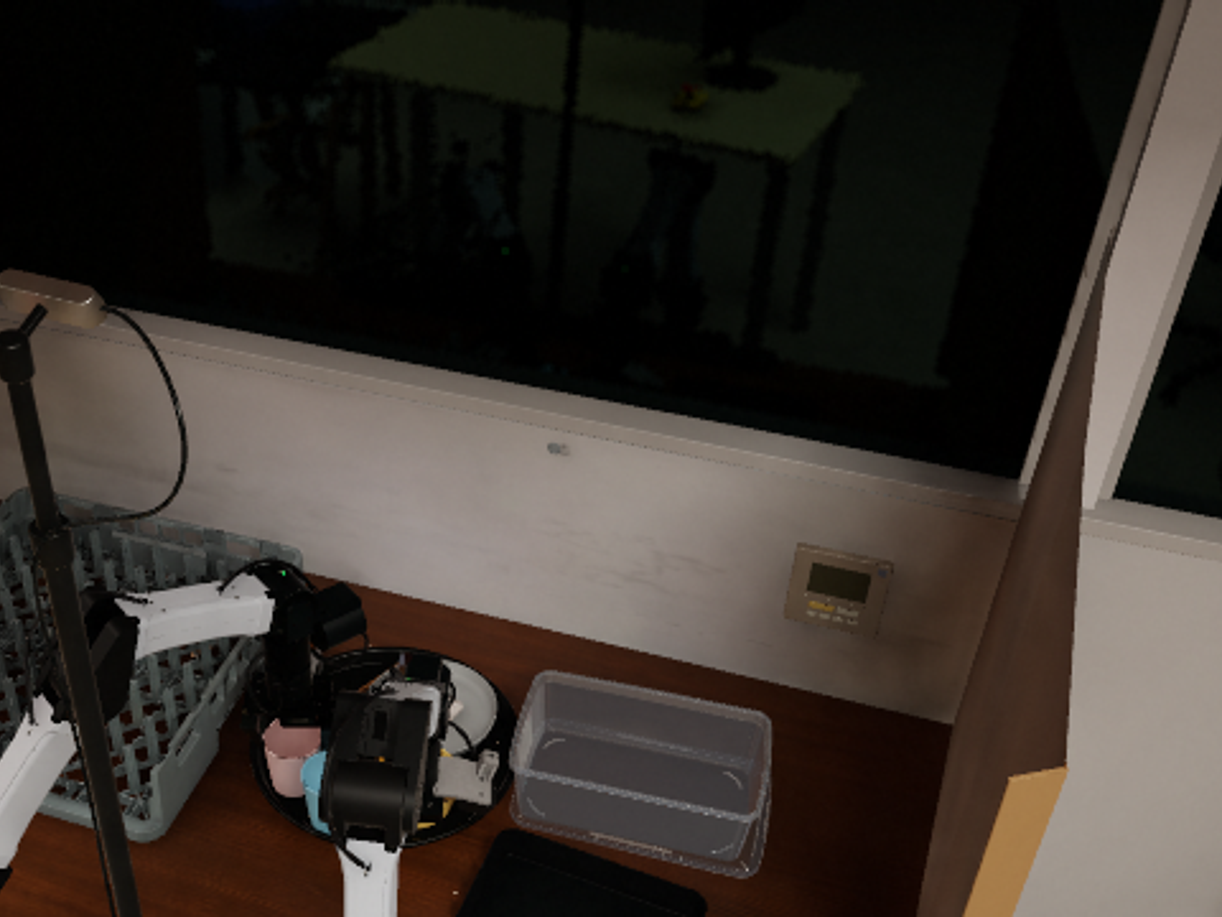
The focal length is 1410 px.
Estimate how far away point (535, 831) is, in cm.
180.0
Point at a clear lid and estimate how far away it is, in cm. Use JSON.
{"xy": [744, 862], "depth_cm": 175.9}
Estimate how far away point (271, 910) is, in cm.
169.6
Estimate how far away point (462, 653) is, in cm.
206.7
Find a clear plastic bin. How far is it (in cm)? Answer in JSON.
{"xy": [650, 750], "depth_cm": 190.7}
